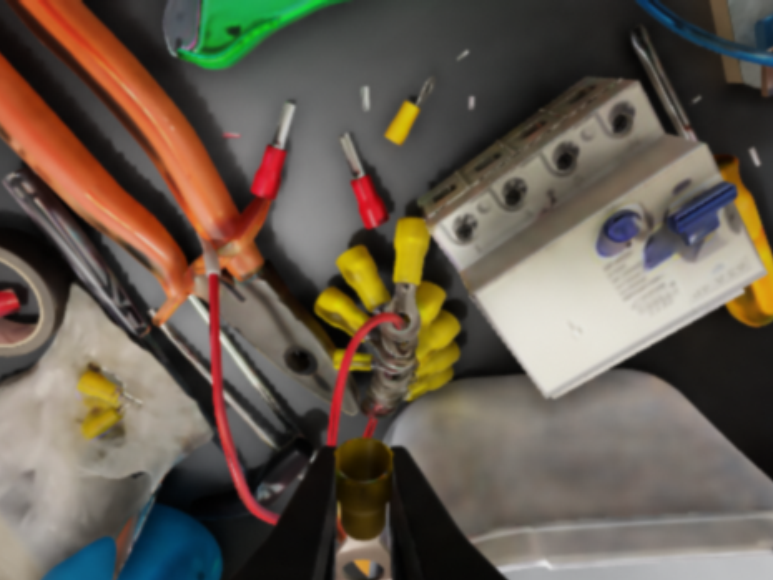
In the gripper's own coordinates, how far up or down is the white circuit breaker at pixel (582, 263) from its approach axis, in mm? 22 millimetres up
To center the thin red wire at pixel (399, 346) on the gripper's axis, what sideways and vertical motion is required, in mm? 16 millimetres right, 29 millimetres down
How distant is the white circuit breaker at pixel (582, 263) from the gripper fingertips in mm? 90 millimetres
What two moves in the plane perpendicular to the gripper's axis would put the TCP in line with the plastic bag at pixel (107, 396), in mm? 112 millimetres left, 61 millimetres down
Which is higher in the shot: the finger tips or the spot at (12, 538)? the finger tips
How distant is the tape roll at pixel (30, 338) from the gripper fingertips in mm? 181 millimetres
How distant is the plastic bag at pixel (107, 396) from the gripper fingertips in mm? 163 millimetres
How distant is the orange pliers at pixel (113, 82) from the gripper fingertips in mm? 154 millimetres
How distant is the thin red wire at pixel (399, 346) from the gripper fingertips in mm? 98 millimetres
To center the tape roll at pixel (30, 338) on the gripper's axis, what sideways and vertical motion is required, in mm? 141 millimetres left, 34 millimetres down
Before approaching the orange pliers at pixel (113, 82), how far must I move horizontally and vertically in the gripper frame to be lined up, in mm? 84 millimetres left, 67 millimetres up
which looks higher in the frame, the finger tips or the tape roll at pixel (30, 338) the tape roll at pixel (30, 338)
